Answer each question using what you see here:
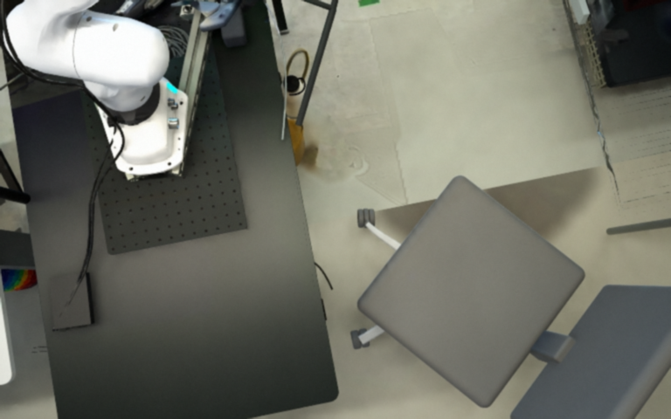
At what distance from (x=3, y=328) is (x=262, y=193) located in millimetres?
637

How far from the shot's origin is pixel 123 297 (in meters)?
1.372

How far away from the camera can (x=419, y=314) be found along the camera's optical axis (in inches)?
64.48

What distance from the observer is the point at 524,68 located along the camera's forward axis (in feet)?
7.277

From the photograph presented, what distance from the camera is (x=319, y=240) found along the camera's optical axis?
213.0cm

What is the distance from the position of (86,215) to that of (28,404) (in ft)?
3.312

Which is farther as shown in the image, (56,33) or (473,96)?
(473,96)

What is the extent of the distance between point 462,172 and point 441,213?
0.545 meters

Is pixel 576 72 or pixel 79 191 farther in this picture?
pixel 576 72

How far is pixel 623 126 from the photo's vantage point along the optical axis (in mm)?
2207

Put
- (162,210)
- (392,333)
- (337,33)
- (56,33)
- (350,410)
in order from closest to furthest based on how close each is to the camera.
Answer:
(56,33) < (162,210) < (392,333) < (350,410) < (337,33)

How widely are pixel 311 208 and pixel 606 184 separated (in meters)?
1.027

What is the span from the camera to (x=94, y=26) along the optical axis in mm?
962

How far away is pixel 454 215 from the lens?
1669 millimetres

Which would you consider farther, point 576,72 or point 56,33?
point 576,72

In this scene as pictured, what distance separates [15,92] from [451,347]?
47.68 inches

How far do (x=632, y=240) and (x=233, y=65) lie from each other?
151.8cm

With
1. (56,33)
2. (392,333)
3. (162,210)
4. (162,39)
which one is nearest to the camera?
(56,33)

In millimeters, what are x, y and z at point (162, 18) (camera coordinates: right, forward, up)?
(-391, 1420, 431)

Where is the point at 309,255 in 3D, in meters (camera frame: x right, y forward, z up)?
(-0.057, 1.392, -0.101)

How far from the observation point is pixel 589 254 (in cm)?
215.4

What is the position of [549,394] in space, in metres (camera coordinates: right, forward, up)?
(0.482, 1.414, -0.415)

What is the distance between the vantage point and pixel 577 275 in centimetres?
166.2
